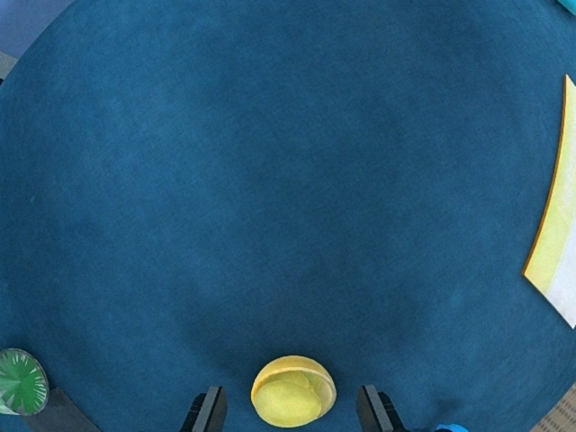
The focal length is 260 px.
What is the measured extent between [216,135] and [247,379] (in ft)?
0.48

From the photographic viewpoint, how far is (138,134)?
129 mm

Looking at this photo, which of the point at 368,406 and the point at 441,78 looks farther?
the point at 441,78

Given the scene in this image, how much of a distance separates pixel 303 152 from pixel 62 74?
0.20 m

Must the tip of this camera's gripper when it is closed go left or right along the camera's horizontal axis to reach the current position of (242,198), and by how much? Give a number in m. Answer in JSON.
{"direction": "left", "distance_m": 0.026}

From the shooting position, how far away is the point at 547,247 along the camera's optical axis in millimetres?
131

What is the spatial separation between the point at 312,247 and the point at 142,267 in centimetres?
10.0

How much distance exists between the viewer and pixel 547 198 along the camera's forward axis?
13.3 cm

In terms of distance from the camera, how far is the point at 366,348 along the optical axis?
0.457 ft

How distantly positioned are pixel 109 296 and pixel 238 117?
0.14 m

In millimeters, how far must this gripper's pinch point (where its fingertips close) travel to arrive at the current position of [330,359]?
34

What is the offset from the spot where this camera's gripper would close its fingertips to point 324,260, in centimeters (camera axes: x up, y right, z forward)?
(7.7, 1.7, 1.6)

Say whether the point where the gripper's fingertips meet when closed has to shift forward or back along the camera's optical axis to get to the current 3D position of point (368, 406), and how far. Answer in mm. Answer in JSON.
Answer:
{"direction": "back", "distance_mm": 21}

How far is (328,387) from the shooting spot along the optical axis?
128 mm

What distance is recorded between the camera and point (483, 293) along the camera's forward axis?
0.14m

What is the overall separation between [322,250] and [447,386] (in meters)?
0.15

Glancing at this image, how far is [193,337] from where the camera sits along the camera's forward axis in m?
0.14

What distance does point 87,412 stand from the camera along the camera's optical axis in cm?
14.6

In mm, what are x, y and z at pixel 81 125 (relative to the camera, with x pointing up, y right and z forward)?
(60, -138, 128)

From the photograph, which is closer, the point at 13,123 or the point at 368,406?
the point at 368,406

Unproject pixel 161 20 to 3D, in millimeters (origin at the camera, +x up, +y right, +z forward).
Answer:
(129, -84, 123)

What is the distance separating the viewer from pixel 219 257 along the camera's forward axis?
13.5 centimetres

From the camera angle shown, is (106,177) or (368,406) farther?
(106,177)

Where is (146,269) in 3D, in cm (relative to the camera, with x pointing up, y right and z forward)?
(-3.1, -8.3, 13.5)

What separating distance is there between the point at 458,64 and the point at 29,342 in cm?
43.0
